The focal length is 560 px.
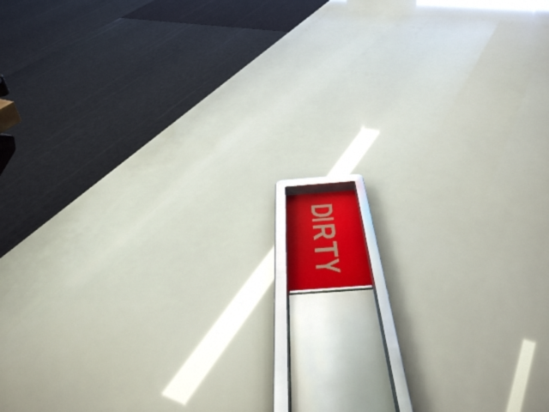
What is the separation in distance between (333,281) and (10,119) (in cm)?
68.9

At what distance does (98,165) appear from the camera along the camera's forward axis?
209.9 cm

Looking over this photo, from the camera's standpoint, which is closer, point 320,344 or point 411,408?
point 411,408

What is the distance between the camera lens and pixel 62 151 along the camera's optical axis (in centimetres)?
221.5

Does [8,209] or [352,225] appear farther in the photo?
[8,209]

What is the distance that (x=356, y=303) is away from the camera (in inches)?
9.66

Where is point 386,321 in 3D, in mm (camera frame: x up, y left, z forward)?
(-48, -46, 231)

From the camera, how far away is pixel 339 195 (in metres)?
0.32

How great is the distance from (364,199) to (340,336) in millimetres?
91

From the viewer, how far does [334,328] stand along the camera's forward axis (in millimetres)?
235

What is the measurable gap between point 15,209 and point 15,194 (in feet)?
0.34

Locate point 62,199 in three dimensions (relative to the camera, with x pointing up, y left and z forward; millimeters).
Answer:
(22, 737, 1936)

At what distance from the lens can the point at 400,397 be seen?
0.662 feet

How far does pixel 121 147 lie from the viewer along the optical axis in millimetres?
2193

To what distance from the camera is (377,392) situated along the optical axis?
8.22 inches

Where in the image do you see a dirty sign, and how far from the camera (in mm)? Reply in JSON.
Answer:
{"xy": [338, 368], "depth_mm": 219}

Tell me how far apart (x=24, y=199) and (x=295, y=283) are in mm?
1918

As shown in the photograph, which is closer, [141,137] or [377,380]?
[377,380]
